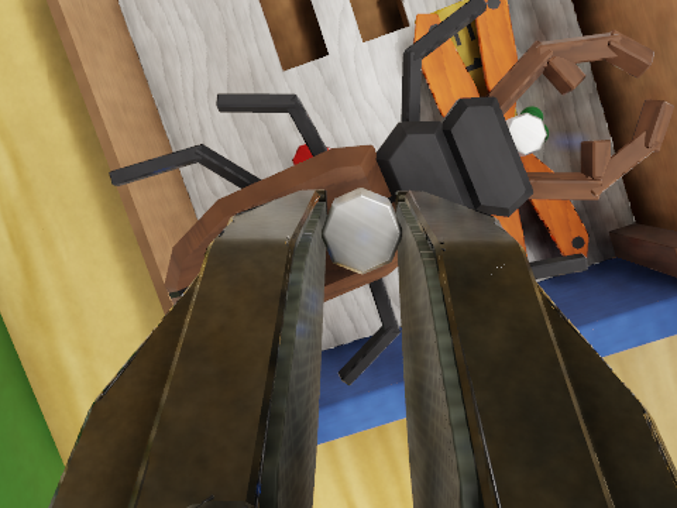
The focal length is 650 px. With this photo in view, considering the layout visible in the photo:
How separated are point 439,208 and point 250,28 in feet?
0.430

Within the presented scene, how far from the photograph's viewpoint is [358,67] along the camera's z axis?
0.183m

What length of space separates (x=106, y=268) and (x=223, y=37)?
0.273 feet

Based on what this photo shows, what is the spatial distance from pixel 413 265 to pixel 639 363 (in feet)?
0.573

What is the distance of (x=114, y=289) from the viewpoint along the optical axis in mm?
211

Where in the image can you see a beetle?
(368, 225)

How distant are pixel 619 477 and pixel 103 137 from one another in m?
0.130

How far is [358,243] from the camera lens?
75 millimetres

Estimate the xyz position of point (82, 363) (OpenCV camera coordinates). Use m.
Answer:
(-0.085, 0.036, 0.214)

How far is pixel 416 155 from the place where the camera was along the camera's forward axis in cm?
9.8

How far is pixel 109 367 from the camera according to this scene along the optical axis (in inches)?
8.43

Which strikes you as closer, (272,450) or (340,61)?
(272,450)

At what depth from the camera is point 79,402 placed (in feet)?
0.709

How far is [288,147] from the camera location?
187 mm

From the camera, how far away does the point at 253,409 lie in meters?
0.041

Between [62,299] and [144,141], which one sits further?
[62,299]

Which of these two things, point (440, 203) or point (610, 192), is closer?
point (440, 203)

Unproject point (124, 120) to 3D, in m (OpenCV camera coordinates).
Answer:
(-0.052, -0.033, 0.158)
